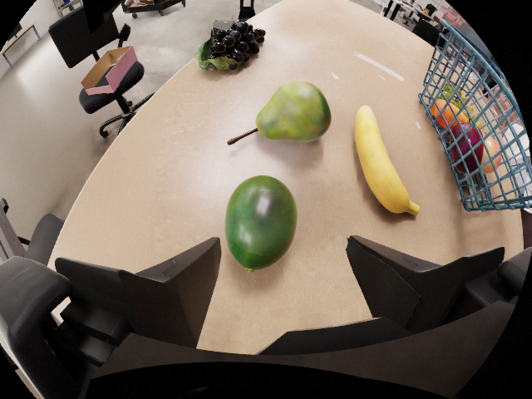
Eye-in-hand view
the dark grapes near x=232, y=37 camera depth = 22.9 cm
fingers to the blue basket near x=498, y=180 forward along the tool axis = 5.2 cm
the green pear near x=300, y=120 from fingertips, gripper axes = right 2.2 cm, up 7.5 cm, forward 10.0 cm
